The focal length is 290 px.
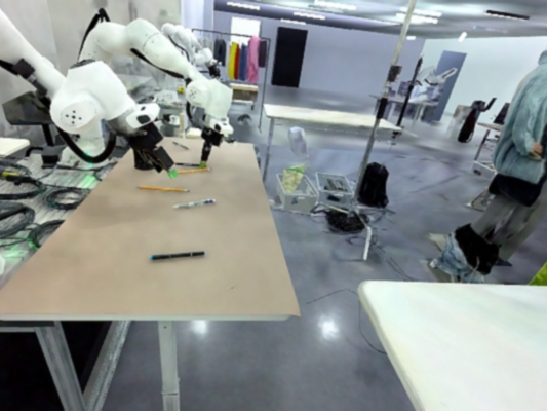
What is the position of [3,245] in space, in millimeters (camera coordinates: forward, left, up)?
(849, 828, -121)

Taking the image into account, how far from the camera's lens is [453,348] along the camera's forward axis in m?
0.61

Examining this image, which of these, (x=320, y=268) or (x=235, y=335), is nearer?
(x=235, y=335)

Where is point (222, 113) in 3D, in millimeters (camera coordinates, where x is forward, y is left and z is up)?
(1122, 202, 355)

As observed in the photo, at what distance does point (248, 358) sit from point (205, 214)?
0.93 metres

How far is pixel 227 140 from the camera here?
1.20 metres

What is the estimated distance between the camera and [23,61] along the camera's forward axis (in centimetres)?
63.4

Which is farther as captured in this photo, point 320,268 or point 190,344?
point 320,268

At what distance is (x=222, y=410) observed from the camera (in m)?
1.24

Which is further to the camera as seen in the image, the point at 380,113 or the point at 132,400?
the point at 380,113

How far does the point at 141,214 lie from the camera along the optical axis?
86.3 cm

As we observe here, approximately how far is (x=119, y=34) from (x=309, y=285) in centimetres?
172.1

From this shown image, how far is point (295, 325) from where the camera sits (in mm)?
1698

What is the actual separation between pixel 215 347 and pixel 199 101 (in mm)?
1194

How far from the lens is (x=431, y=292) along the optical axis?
2.464 ft

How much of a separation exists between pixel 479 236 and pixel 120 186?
2.30 metres

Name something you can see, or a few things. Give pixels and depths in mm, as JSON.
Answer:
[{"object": "box", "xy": [307, 195], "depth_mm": 2843}]

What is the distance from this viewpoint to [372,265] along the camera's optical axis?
2309 millimetres
